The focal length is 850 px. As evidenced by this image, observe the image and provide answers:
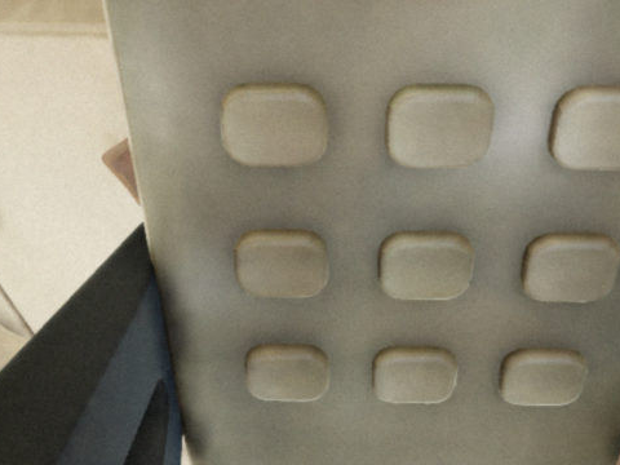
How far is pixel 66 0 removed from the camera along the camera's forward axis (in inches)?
11.29

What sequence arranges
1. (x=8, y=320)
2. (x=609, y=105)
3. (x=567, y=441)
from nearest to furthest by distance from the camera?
(x=609, y=105)
(x=567, y=441)
(x=8, y=320)

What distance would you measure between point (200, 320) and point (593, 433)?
36mm

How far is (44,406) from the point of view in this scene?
5.1 cm

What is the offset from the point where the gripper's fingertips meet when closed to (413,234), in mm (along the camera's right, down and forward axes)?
(-2, -3, -24)

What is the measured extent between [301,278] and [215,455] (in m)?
0.025

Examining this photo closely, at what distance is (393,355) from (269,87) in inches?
1.02

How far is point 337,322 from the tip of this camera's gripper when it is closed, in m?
0.019

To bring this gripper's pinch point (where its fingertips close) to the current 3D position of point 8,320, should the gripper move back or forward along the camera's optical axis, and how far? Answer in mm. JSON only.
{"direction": "forward", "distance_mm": 441}

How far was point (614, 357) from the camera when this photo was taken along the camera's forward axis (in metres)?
0.069

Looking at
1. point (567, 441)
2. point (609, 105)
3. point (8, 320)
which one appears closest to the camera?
point (609, 105)

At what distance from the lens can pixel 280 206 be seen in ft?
0.199

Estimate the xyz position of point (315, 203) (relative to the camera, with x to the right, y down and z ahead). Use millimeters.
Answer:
(0, -2, 60)

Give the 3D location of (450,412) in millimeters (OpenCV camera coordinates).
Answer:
(12, 16, 74)

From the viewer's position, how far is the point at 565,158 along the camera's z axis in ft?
0.183

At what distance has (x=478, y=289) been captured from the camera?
0.065 meters

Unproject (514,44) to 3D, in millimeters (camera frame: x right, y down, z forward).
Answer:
(13, -12, 52)

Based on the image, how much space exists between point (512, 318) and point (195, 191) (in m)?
0.027

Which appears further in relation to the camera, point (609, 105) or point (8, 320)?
point (8, 320)

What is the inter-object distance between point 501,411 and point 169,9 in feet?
0.146

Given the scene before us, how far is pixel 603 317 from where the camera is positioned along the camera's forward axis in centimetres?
6.7

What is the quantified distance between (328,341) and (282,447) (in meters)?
0.015

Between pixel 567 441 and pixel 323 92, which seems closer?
pixel 323 92

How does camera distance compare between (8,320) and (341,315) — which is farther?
(8,320)

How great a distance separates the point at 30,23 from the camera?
0.926ft

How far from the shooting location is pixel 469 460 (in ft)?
0.258
